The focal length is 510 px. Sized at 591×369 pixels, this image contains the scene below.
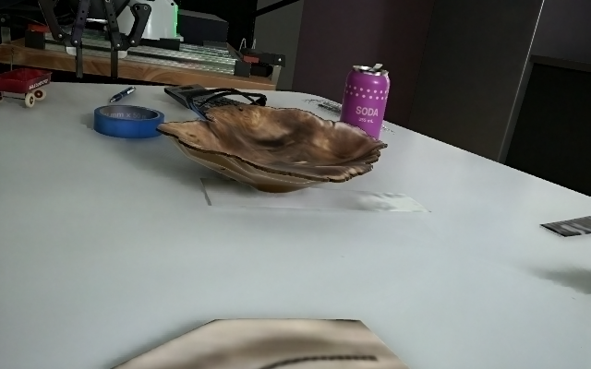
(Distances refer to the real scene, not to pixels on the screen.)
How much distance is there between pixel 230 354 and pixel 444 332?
15.7 cm

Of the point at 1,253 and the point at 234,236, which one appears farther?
the point at 234,236

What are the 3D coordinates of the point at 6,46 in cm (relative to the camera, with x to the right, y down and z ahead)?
(-62.0, -29.6, 110.2)

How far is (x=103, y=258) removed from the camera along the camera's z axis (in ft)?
1.257

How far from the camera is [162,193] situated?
520 mm

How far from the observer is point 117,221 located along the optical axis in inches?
17.50

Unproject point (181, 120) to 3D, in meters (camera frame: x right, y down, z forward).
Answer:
(-0.181, -0.102, 0.817)

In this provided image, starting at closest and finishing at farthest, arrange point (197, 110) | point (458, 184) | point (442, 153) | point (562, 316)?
point (562, 316) < point (458, 184) < point (197, 110) < point (442, 153)

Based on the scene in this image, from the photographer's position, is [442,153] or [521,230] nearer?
[521,230]

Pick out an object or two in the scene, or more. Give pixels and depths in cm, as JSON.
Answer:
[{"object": "brown wooden dish", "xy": [288, 148], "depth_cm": 68.6}, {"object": "blue tape roll", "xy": [138, 122], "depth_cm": 67.5}, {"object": "black strip", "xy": [579, 229], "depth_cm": 58.9}, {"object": "dark glasses", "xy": [261, 100], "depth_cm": 83.0}, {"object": "red toy wagon", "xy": [30, 88], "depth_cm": 75.0}]

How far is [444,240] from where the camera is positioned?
1.672ft

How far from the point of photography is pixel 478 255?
48.6 cm

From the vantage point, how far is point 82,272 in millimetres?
361

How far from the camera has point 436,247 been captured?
19.28 inches

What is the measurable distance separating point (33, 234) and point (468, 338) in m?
0.334

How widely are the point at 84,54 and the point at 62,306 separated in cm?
98.2

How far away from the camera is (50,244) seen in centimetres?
39.2

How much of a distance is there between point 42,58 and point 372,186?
831mm
